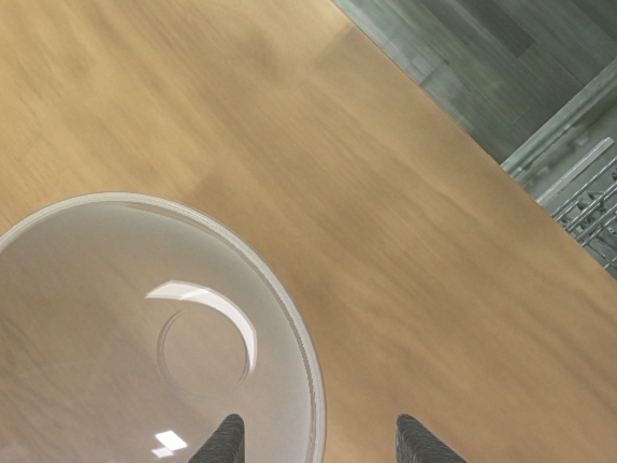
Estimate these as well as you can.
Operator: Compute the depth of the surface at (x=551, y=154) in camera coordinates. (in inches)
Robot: Close to 31.3 inches.
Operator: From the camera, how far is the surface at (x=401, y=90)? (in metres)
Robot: The surface at (x=401, y=90) sits about 0.273 metres away.
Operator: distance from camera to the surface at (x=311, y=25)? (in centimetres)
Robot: Depth: 28.2 centimetres.
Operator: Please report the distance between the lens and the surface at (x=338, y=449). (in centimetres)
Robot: Depth: 28.6 centimetres.
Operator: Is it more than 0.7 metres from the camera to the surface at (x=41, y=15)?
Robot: No.
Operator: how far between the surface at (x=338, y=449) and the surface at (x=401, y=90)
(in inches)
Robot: Just about 7.1 inches.
